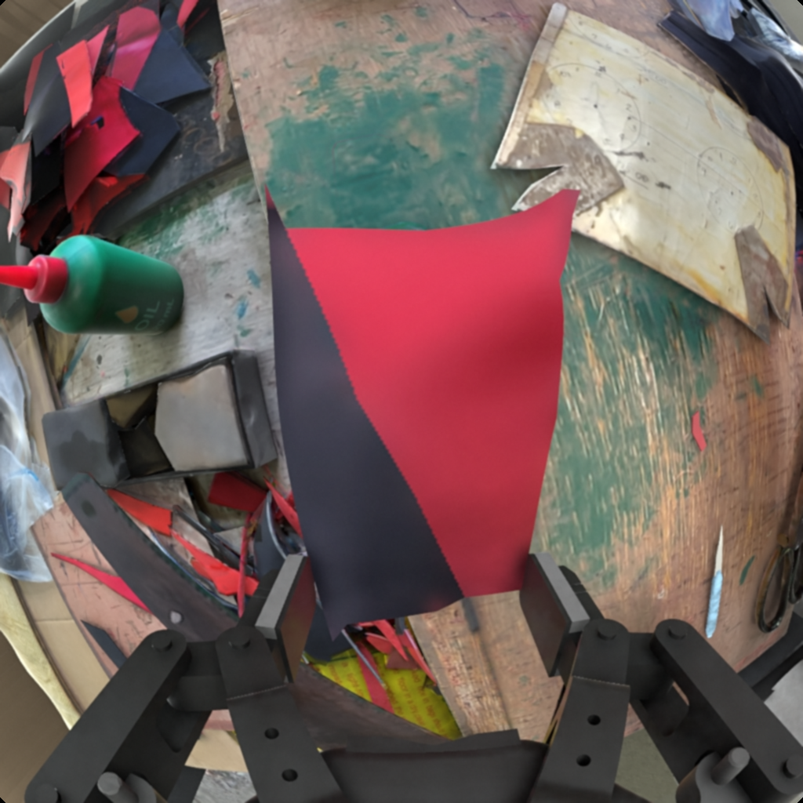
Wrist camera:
| TCP lateral offset to the pale sharpening stone seen at (205, 421) | left 11.7 centimeters |
| TCP lateral offset to the green glue bottle seen at (90, 295) | left 16.1 centimeters |
| TCP lateral offset to the large saw blade seen at (134, 558) | left 12.6 centimeters |
| TCP lateral offset to the stained cream card seen at (701, 219) | right 16.8 centimeters |
| fingers to the green glue bottle seen at (90, 295) forward along the approach axis | 4.7 centimeters |
| gripper advance to level with the large saw blade seen at (134, 558) | 1.7 centimeters |
| the stained cream card seen at (701, 219) forward separation from the gripper tips along the gripper's pointing direction | 7.2 centimeters |
| the pale sharpening stone seen at (205, 421) vertical alignment error from the gripper axis, hand camera | up 3.1 centimeters |
